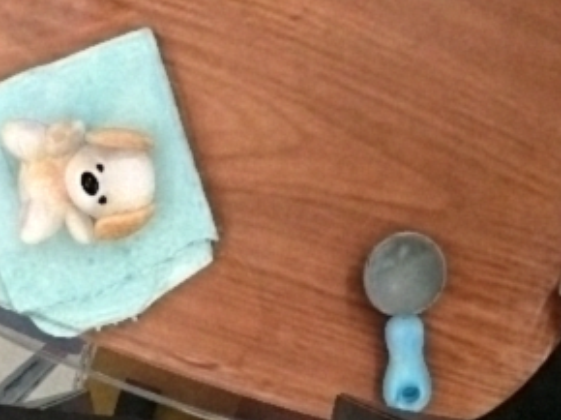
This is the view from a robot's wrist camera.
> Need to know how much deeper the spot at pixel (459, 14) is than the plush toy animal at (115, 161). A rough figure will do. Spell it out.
Four centimetres.
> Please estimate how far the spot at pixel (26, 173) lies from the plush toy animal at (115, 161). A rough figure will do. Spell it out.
Four centimetres.
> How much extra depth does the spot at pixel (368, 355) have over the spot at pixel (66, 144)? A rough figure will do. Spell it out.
Five centimetres.
